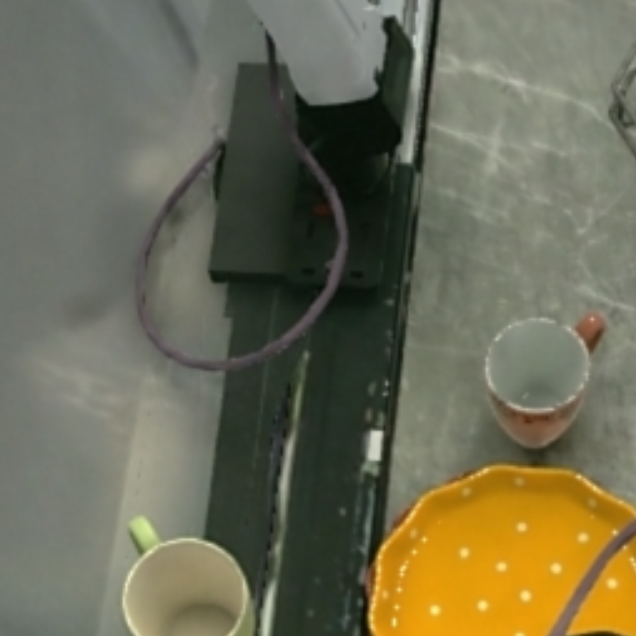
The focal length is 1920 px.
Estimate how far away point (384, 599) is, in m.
1.291
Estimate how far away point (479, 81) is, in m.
1.466
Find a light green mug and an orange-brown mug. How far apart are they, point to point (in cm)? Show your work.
Light green mug: at (189, 632), depth ≈ 132.8 cm
Orange-brown mug: at (527, 396), depth ≈ 135.6 cm
Gap across the image ≈ 29.0 cm
Depth gap = 135.6 - 132.8 = 2.8 cm
Straight-line distance = √(gap across the image² + depth gap²) = √(29.0² + 2.8²) = 29.1 cm
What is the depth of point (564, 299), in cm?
138.6
